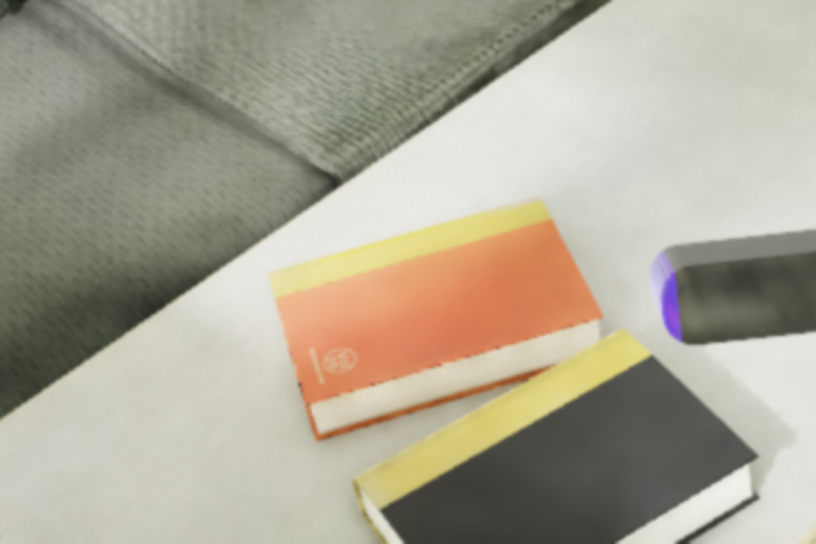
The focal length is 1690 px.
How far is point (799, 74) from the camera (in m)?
1.591
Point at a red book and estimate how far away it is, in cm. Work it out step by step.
Location: (347, 319)
Endpoints: (291, 357), (580, 271)
Apparent size = sqrt((580 - 291)^2 + (357 - 271)^2) = 302 px
Physical size: about 24.2 cm
Depth = focal length * physical size / apparent size = 1690 * 24.2 / 302 = 135.4 cm
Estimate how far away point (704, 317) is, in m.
0.560
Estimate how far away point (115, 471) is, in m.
1.320
